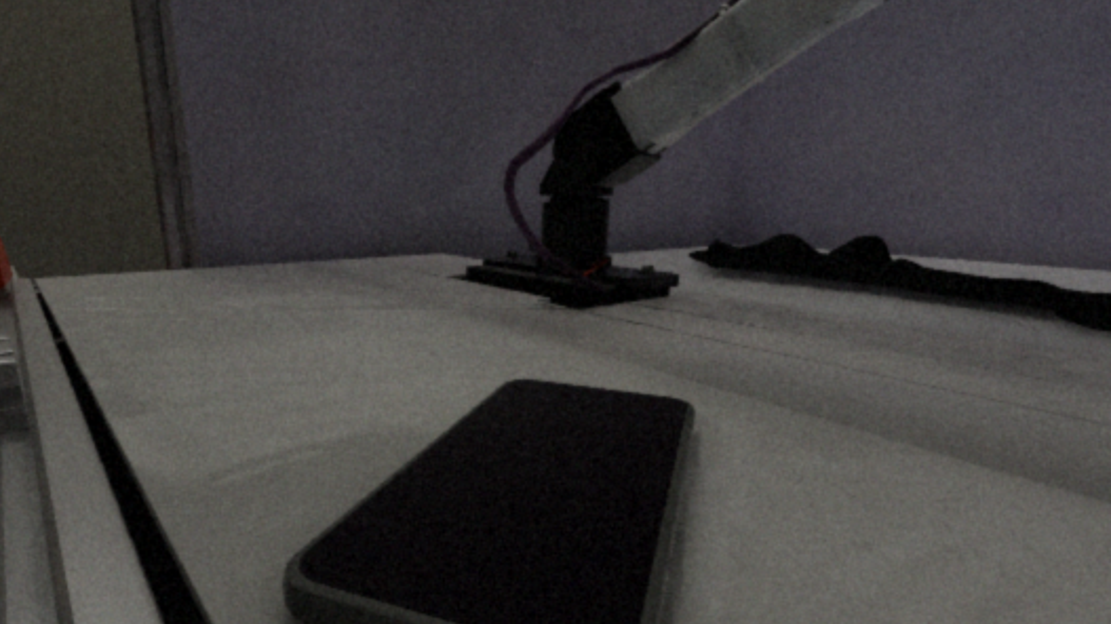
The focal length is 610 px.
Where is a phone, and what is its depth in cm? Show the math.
Location: (532, 519)
Endpoints: (352, 507), (670, 562)
Size in pixels = √((670 − 352)² + (562 − 507)²) = 323 px
Real size ≈ 7.3 cm
Distance from the camera = focal length × real size / size in pixels = 610 × 7.3 / 323 = 13.8 cm
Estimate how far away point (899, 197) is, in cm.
102.2
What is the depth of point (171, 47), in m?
0.597
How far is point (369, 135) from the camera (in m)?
0.744
